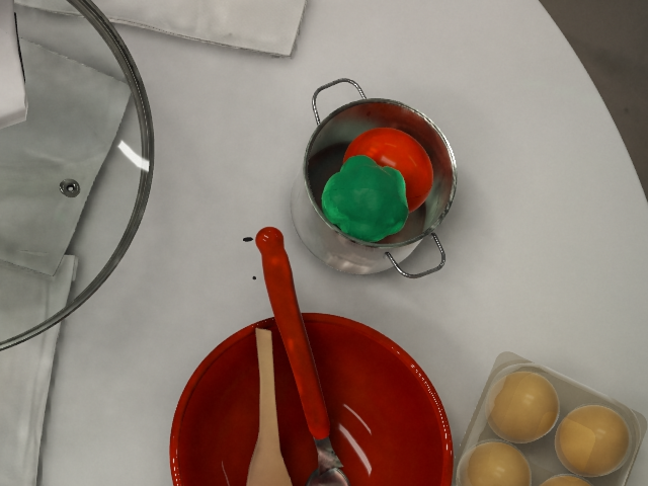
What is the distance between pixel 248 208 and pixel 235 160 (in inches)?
1.28

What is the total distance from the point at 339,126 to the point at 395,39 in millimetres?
99

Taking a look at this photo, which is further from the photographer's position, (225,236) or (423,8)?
(423,8)

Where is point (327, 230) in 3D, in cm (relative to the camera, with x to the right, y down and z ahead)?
(0.2, -0.7, 97.9)

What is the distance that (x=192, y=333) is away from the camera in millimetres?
1002

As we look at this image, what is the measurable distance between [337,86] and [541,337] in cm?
20.7

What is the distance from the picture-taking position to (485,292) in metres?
1.041

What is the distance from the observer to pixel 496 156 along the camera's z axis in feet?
3.517

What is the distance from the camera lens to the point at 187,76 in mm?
1055

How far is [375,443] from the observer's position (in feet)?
3.243

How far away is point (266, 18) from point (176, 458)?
1.012ft

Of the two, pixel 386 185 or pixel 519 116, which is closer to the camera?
pixel 386 185

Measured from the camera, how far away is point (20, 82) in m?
0.653

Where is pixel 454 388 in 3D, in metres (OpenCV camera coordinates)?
(0.080, 0.089, 1.018)

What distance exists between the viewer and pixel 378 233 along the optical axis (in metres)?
0.969

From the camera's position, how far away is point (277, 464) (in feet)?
3.149

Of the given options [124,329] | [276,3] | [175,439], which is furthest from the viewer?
[276,3]
